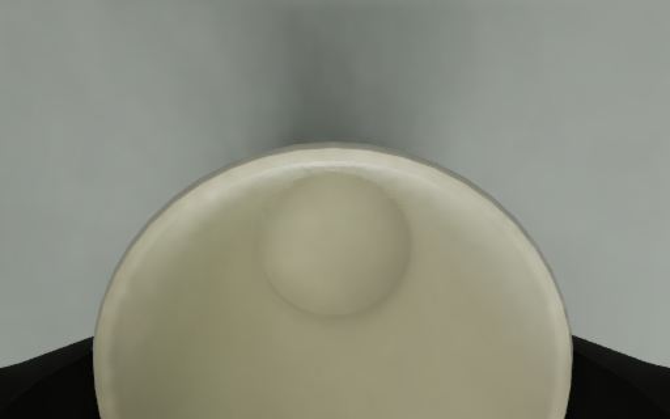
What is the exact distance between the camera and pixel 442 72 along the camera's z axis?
0.13 m

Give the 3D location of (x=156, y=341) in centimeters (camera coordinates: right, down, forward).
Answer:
(-3.3, 2.4, 7.2)

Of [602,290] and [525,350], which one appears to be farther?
[602,290]

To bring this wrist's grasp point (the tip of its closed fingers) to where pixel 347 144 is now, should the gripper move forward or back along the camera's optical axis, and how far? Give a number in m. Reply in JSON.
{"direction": "back", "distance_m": 0.034}

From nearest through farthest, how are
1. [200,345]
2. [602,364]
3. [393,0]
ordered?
1. [602,364]
2. [200,345]
3. [393,0]

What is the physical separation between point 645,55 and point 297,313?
0.487 ft

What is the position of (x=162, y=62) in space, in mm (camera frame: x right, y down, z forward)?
(-59, -50, 133)

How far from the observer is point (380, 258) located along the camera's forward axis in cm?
13.6

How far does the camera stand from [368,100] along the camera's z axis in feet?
0.44

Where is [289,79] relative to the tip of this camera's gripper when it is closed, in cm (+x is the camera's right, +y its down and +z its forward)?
(-1.5, -6.9, 4.7)

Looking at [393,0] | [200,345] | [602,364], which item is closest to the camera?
[602,364]

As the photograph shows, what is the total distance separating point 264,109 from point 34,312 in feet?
0.39

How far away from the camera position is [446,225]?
8.6cm

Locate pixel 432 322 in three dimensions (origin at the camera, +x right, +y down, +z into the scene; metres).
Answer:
(0.026, 0.031, 0.105)

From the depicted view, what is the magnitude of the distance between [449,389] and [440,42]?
10.7 cm

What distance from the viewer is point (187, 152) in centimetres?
13.8

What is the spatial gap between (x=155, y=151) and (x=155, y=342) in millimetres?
86

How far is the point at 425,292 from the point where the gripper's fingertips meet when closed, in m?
0.04

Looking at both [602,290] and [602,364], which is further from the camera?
[602,290]

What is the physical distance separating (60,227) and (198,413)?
4.09 inches

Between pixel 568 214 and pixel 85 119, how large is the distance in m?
0.18

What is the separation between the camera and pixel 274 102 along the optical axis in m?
0.14

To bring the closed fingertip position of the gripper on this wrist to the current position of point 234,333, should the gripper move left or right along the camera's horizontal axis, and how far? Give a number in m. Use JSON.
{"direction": "left", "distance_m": 0.027}

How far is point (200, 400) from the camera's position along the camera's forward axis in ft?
0.27

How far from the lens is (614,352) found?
5.7 centimetres

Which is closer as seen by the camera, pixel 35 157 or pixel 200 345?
pixel 200 345

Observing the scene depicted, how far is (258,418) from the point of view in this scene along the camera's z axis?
8.9cm
